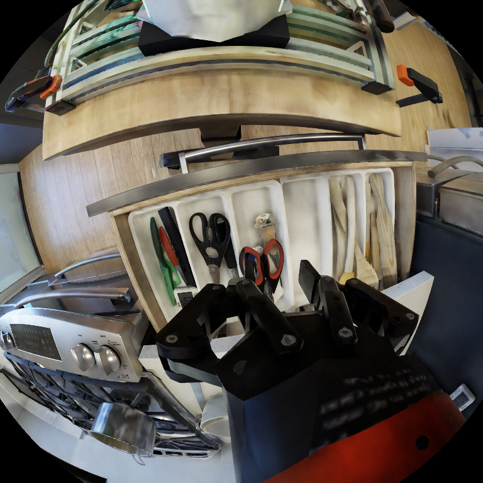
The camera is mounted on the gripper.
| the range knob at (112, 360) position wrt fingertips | 0.260 metres to the left / 0.205 metres down / 0.033 metres forward |
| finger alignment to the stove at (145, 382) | 0.214 metres to the left / 0.268 metres down |
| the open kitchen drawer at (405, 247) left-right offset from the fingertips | 0.377 metres to the right |
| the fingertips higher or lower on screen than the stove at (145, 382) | higher |
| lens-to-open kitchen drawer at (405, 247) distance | 0.374 metres |
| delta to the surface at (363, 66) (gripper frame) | 0.142 metres to the right / 0.261 metres up / 0.069 metres forward |
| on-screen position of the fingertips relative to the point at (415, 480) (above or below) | above |
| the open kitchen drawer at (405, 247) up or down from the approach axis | down |
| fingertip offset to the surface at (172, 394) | 0.185 metres to the left / 0.355 metres down / 0.067 metres forward |
